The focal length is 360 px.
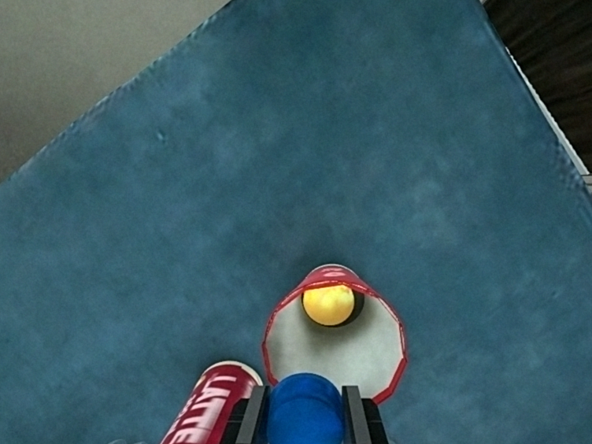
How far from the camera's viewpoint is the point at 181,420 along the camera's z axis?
22.4cm

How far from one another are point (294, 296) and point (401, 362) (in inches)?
2.67

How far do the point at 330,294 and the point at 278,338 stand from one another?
6.6cm

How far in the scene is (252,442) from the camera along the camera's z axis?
115 millimetres

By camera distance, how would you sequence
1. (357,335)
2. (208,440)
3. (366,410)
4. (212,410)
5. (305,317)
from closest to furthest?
(366,410) < (208,440) < (212,410) < (357,335) < (305,317)

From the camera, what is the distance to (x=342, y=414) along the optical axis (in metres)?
0.14

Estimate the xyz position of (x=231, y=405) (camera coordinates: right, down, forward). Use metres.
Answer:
(-0.045, 0.132, 0.242)

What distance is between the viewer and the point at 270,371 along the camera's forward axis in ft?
0.62

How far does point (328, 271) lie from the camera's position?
0.23m

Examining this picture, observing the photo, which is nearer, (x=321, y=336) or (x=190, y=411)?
(x=190, y=411)

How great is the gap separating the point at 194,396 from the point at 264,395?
0.14 m

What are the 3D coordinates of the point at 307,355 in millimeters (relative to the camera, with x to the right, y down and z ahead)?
(8, 94, 233)

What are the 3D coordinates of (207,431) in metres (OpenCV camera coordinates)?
(-0.054, 0.132, 0.212)

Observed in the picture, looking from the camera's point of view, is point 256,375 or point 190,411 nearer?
point 190,411

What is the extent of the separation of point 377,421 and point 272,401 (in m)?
0.04

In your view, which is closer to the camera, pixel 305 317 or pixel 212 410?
pixel 212 410

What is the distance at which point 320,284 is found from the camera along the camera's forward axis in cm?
18.0

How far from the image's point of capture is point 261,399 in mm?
139

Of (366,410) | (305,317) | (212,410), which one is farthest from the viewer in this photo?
(305,317)

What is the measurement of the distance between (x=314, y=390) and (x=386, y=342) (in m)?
0.09

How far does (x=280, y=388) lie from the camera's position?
145 mm

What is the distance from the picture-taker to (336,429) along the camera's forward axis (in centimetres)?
13.2
